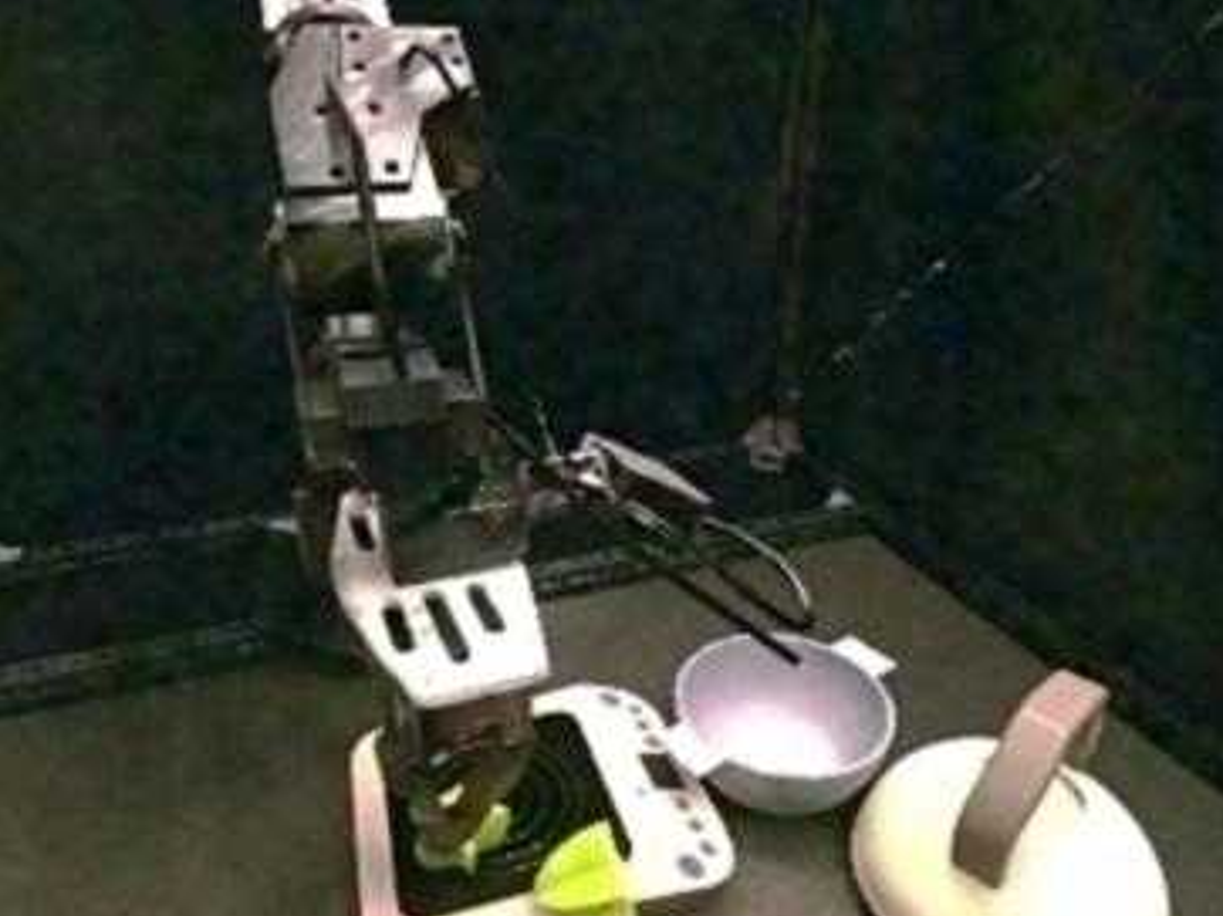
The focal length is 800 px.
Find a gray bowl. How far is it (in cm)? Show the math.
Position in the image: (755, 748)
Opposite edges: (675, 725), (895, 725)
Span in pixels = 895 − 675 = 220 px
True span ≈ 12.2 cm
Depth = focal length × true span ÷ span in pixels = 800 × 12.2 ÷ 220 = 44.4 cm
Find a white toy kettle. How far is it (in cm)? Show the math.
Position in the image: (1052, 883)
Opposite edges: (872, 903), (1138, 826)
Span in pixels = √((1138 − 872)² + (903 − 826)²) = 277 px
True span ≈ 12.2 cm
Depth = focal length × true span ÷ span in pixels = 800 × 12.2 ÷ 277 = 35.2 cm
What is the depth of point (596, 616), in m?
0.609
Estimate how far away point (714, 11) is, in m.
0.656
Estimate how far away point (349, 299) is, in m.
0.241
